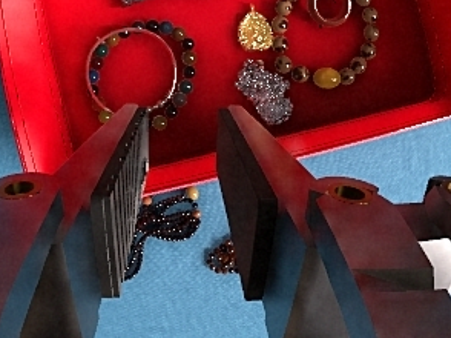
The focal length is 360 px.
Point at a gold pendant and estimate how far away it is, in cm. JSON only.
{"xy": [250, 33], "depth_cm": 19.5}
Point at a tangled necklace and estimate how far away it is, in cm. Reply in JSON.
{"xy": [266, 91], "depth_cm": 19.7}
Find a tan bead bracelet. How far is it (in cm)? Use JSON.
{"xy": [329, 77], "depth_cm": 18.9}
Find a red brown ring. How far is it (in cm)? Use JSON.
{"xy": [310, 2], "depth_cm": 18.4}
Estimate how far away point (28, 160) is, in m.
0.145
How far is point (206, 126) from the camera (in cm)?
20.7
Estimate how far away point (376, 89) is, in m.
0.202
